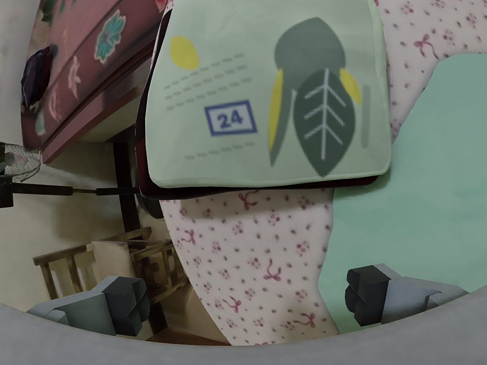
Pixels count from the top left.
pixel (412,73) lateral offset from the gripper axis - Right 17 cm.
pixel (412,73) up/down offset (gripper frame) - Up 14 cm.
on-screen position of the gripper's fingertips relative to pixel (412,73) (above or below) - Below.
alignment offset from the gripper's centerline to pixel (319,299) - Right 9 cm, then down 10 cm.
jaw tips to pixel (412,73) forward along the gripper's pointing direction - 11 cm.
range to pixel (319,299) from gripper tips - 21 cm.
